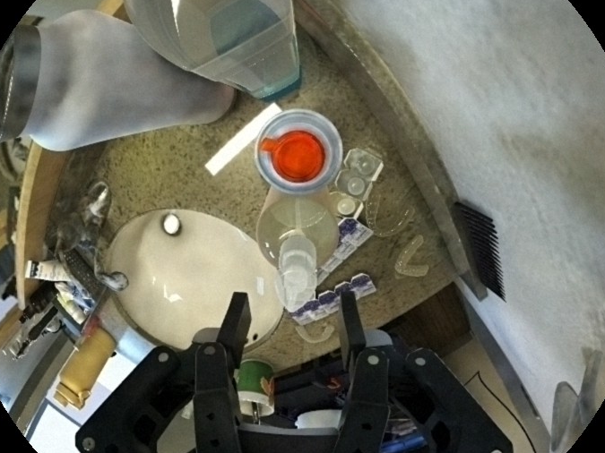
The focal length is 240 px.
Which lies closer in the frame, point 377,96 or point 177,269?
point 377,96

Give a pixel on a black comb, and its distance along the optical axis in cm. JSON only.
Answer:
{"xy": [482, 233], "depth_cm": 20.3}

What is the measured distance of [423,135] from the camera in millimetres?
199

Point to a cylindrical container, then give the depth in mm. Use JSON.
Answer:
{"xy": [122, 73], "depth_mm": 70}

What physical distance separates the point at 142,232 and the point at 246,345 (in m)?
0.354

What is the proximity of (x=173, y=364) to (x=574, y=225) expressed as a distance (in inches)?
7.81

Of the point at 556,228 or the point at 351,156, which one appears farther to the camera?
the point at 351,156

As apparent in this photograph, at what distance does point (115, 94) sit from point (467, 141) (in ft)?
0.715

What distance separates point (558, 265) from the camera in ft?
0.304

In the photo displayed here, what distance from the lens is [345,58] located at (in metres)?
0.194

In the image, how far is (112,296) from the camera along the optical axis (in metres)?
0.405

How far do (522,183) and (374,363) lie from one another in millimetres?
137

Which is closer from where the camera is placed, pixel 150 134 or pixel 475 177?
pixel 475 177

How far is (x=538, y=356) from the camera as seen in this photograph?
159 millimetres

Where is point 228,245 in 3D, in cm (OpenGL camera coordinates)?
(-15.8, -4.1, -49.5)

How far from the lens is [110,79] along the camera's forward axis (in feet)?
0.213

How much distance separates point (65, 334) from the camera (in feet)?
2.654

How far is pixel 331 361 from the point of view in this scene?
19.11 inches

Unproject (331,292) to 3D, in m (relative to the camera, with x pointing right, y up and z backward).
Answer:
(0.045, -0.102, -0.363)
